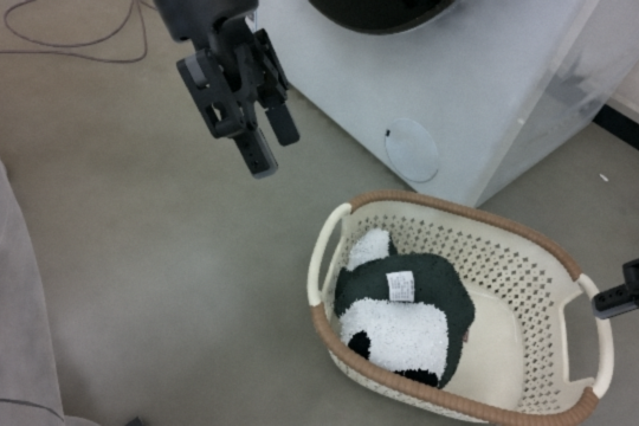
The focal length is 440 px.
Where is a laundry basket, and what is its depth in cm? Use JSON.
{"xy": [491, 359], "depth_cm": 53.0}
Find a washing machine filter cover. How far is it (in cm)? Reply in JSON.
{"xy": [407, 136], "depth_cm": 63.0}
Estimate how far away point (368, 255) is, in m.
0.500
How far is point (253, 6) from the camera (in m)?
0.336
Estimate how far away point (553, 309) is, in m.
0.508
